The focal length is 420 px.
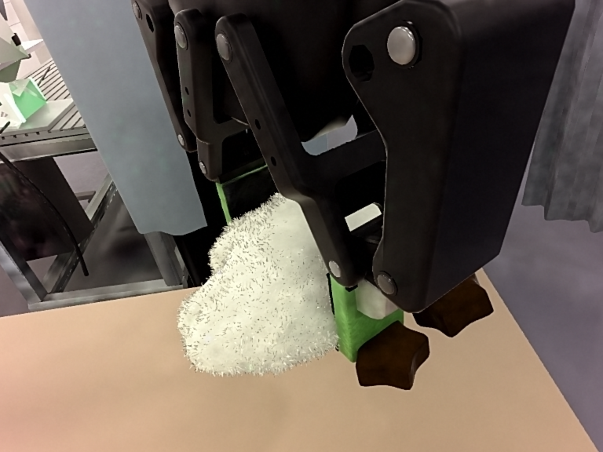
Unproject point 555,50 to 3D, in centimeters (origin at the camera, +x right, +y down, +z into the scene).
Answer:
(3.9, -2.7, 6.4)

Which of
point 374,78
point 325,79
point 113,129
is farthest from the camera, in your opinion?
point 113,129

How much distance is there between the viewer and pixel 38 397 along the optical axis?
25.9 cm

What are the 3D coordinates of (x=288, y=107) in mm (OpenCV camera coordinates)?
(-3, -28, 97)

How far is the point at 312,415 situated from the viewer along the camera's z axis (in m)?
0.226

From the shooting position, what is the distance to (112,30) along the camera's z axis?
2.338ft

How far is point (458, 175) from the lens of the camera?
66 mm

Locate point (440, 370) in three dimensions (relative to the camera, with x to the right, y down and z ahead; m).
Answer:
(0.079, 0.082, 0.237)

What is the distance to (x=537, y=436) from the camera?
20.2 centimetres

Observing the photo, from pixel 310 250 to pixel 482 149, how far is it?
0.073 meters

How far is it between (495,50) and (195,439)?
0.233 m

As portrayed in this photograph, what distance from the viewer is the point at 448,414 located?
217 mm

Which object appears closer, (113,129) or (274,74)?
(274,74)

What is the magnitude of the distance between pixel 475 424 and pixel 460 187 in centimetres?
18.8

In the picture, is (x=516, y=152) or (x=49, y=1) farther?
(x=49, y=1)

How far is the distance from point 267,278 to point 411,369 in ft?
0.158

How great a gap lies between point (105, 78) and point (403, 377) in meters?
0.821

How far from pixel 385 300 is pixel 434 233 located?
35mm

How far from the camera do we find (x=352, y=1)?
0.073 metres

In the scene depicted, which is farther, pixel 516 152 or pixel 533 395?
pixel 533 395

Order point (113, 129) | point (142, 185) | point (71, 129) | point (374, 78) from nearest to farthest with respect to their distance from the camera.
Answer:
point (374, 78) < point (113, 129) < point (142, 185) < point (71, 129)

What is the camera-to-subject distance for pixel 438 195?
0.066 m

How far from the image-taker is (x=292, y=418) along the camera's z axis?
226 millimetres
